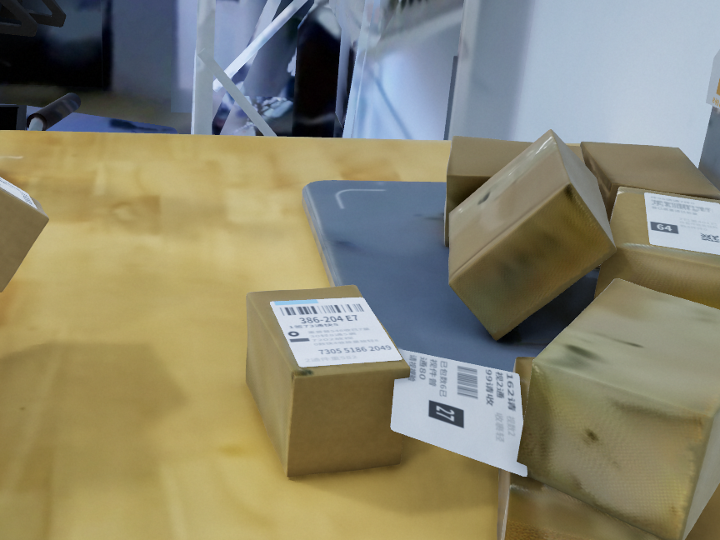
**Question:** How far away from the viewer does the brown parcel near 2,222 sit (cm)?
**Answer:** ~81 cm

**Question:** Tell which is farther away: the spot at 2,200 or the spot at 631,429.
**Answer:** the spot at 2,200

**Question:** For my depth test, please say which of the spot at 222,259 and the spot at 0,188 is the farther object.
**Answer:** the spot at 222,259

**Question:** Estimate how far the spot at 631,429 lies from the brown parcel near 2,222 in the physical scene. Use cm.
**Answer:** ~49 cm

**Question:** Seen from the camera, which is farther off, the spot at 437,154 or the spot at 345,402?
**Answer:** the spot at 437,154

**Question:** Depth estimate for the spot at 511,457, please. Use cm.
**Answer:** ~67 cm

